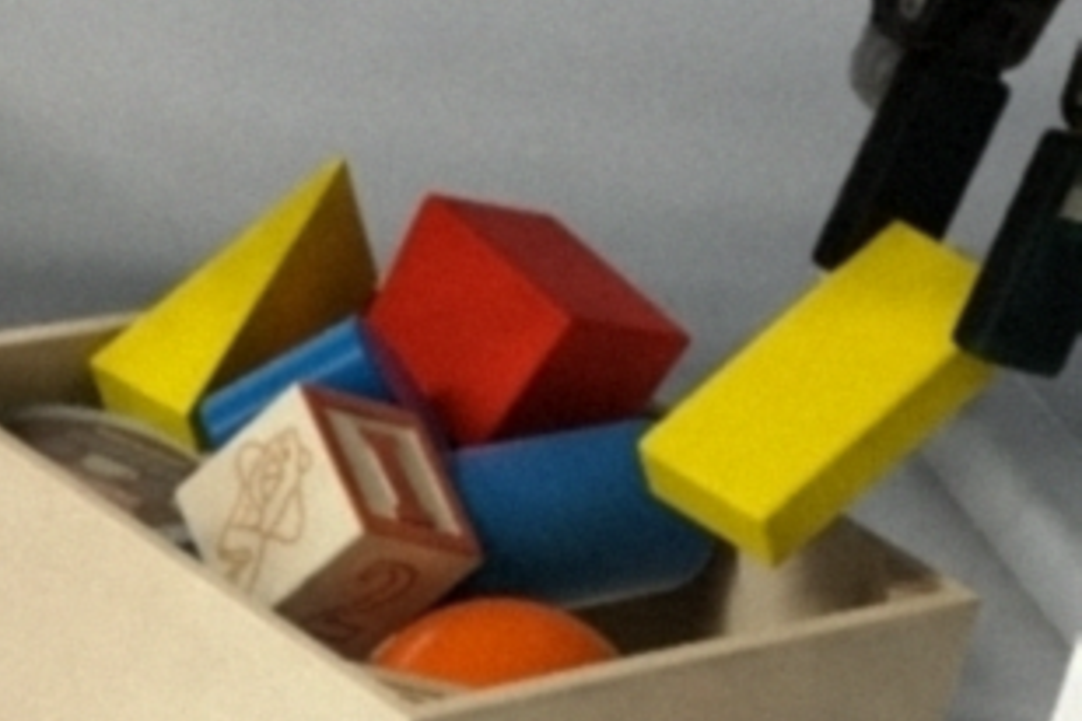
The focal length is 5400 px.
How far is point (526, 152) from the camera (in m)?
1.198
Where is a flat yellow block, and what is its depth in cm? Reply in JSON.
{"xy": [751, 425], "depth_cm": 85.5}
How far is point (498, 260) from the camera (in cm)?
89.4
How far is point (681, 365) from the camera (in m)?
1.103
